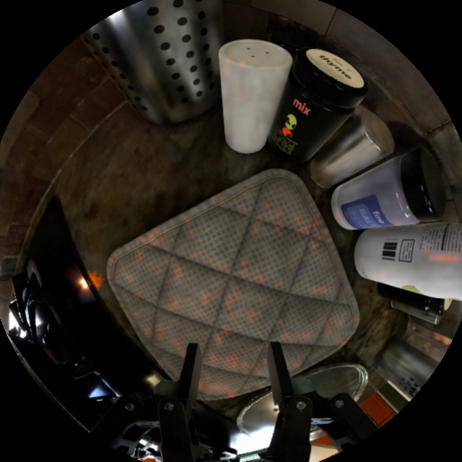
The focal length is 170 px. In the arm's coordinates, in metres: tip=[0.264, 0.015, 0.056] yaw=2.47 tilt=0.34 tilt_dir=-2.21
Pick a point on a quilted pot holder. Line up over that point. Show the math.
Quilted pot holder: pixel (285, 258)
Spot straight below the gripper: (233, 324)
Gap right in the image ≈ 0.040 m
Gap up in the image ≈ 0.055 m
Image right, in the arm's axes = (cos(yaw), sin(yaw)) = (cos(2.47), sin(2.47)) = (-0.783, 0.622)
Image up, in the arm's axes = (-sin(yaw), cos(yaw)) = (-0.622, -0.783)
Move = gap right · image right + gap up · image up = 0.040 · (-0.783, 0.622) + 0.055 · (-0.622, -0.783) = (-0.066, -0.018) m
Target = tip + move = (0.264, 0.015) + (-0.066, -0.018) = (0.198, -0.003) m
Length of the move = √((-0.066)² + (-0.018)²) = 0.068 m
Already lined up (within 0.02 m)? 0.068 ≥ 0.02, so no
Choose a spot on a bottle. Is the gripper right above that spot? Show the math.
Bottle: pixel (355, 211)
Spot straight below the gripper: (233, 324)
Gap right in the image ≈ 0.092 m
Gap up in the image ≈ 0.091 m
Image right, in the arm's axes = (cos(yaw), sin(yaw)) = (cos(2.47), sin(2.47)) = (-0.783, 0.622)
Image up, in the arm's axes = (-sin(yaw), cos(yaw)) = (-0.622, -0.783)
Move = gap right · image right + gap up · image up = 0.092 · (-0.783, 0.622) + 0.091 · (-0.622, -0.783) = (-0.129, -0.014) m
Target = tip + move = (0.264, 0.015) + (-0.129, -0.014) = (0.135, 0.001) m
Length of the move = √((-0.129)² + (-0.014)²) = 0.130 m
Lined up (within 0.02 m)? 0.130 ≥ 0.02, so no
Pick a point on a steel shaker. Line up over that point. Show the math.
Steel shaker: pixel (356, 151)
Spot straight below the gripper: (233, 324)
Gap right in the image ≈ 0.075 m
Gap up in the image ≈ 0.124 m
Image right, in the arm's axes = (cos(yaw), sin(yaw)) = (cos(2.47), sin(2.47)) = (-0.783, 0.622)
Image up, in the arm's axes = (-sin(yaw), cos(yaw)) = (-0.622, -0.783)
Move = gap right · image right + gap up · image up = 0.075 · (-0.783, 0.622) + 0.124 · (-0.622, -0.783) = (-0.136, -0.050) m
Target = tip + move = (0.264, 0.015) + (-0.136, -0.050) = (0.128, -0.035) m
Length of the move = √((-0.136)² + (-0.050)²) = 0.145 m
Already lined up (within 0.02 m)? 0.145 ≥ 0.02, so no
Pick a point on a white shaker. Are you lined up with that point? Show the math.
White shaker: pixel (259, 88)
Spot straight below the gripper: (233, 324)
Gap right in the image ≈ 0.013 m
Gap up in the image ≈ 0.147 m
Image right, in the arm's axes = (cos(yaw), sin(yaw)) = (cos(2.47), sin(2.47)) = (-0.783, 0.622)
Image up, in the arm's axes = (-sin(yaw), cos(yaw)) = (-0.622, -0.783)
Move = gap right · image right + gap up · image up = 0.013 · (-0.783, 0.622) + 0.147 · (-0.622, -0.783) = (-0.102, -0.107) m
Target = tip + move = (0.264, 0.015) + (-0.102, -0.107) = (0.162, -0.092) m
Length of the move = √((-0.102)² + (-0.107)²) = 0.148 m
Lined up (within 0.02 m)? 0.148 ≥ 0.02, so no
